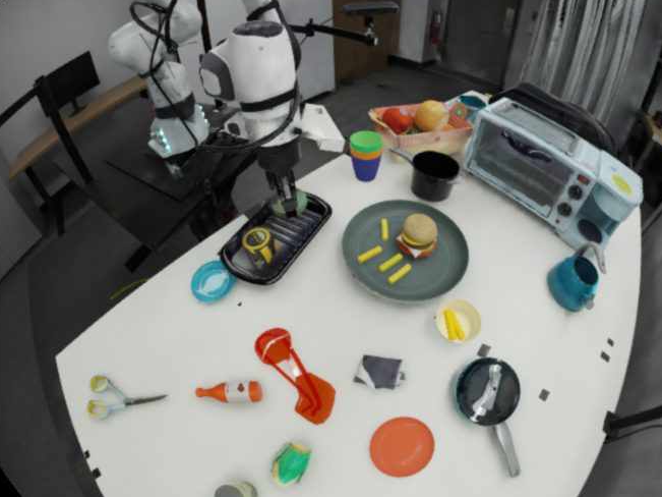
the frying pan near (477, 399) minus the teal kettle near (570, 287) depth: -75 mm
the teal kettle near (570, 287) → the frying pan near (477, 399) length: 302 mm
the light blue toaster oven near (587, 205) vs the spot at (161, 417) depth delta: 154 mm
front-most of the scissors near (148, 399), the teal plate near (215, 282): the scissors
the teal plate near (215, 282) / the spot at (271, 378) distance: 226 mm
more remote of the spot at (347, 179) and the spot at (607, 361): the spot at (347, 179)
